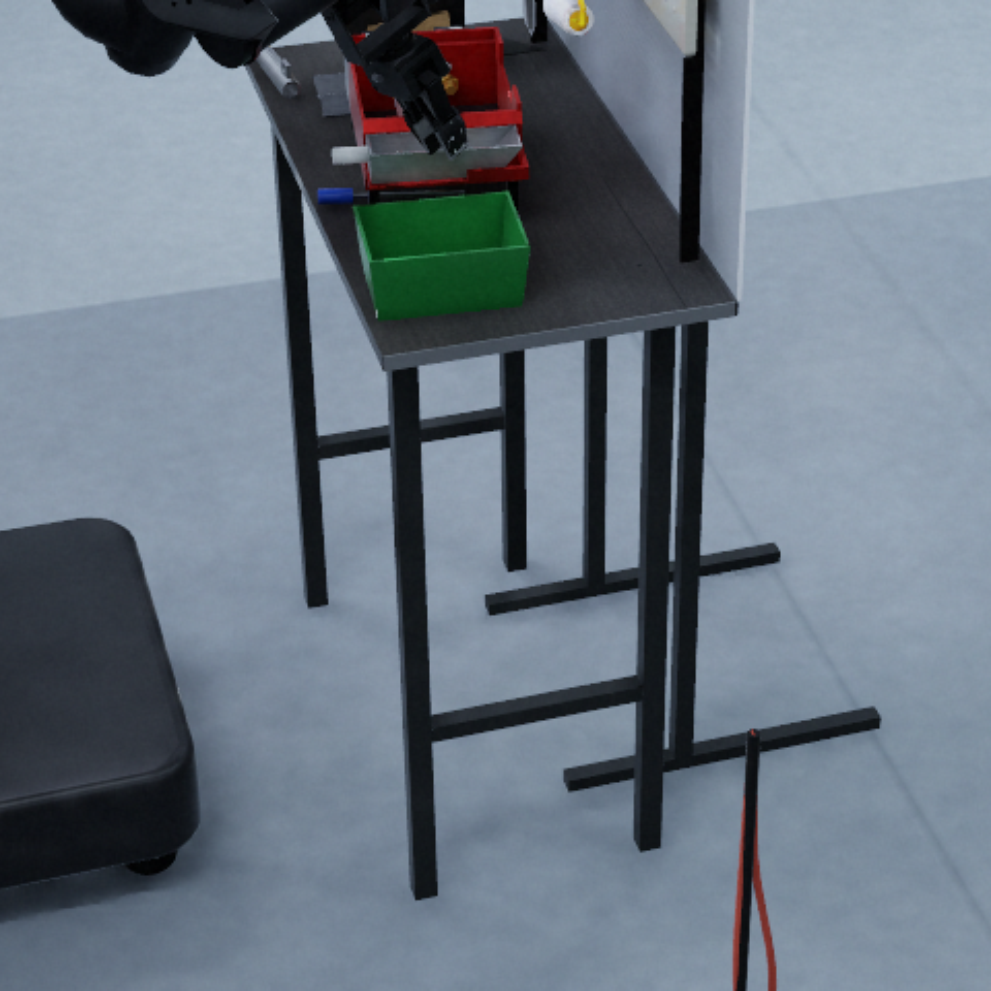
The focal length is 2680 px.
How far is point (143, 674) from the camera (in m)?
3.43
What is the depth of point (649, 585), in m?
3.25
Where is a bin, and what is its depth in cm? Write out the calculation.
Location: (428, 254)
Edge pixels: (363, 263), (530, 246)
Size in the image = √((530 - 363)² + (263 - 246)²) = 168 px
Actual size ≈ 18.1 cm
Distance from the camera = focal length × actual size / size in the image = 2680 × 18.1 / 168 = 288.7 cm
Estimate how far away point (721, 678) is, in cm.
379.6
